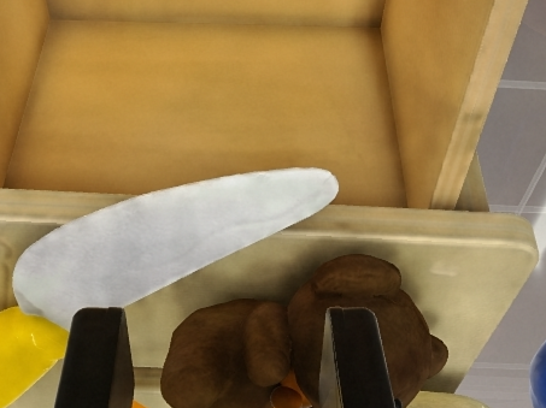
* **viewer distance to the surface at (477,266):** 18 centimetres
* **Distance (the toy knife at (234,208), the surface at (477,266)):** 6 centimetres
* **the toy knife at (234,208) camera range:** 15 centimetres
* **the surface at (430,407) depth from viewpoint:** 21 centimetres
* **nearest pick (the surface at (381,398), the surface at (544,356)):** The surface at (381,398)
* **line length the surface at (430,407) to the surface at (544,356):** 22 centimetres
